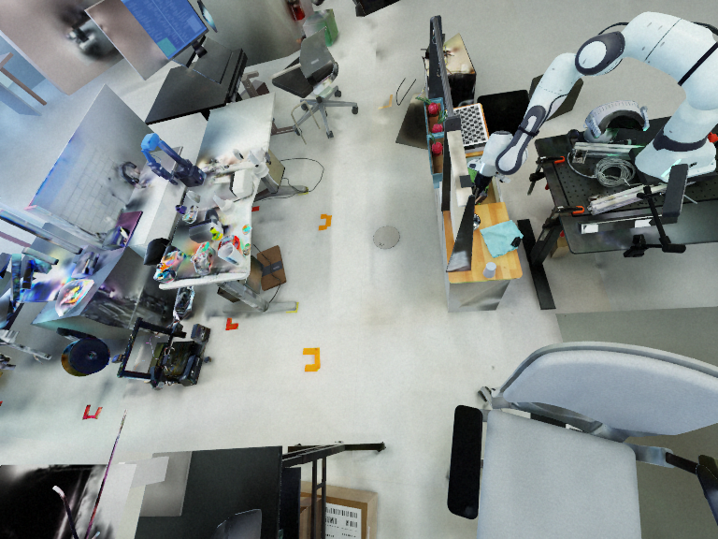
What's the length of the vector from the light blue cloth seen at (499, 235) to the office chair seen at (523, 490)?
Approx. 956 millimetres.

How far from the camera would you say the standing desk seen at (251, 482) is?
Approx. 807 millimetres.

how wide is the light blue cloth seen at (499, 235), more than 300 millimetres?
No.

